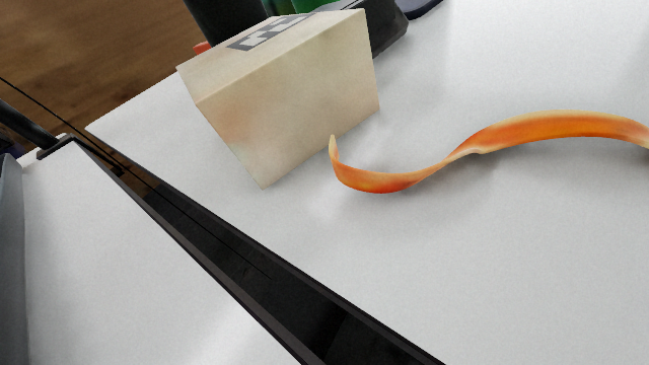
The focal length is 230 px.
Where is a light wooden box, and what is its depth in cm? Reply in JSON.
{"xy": [267, 110], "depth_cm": 11.5}
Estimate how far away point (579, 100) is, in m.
0.11
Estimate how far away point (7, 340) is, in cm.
9.2
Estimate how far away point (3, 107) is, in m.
0.31
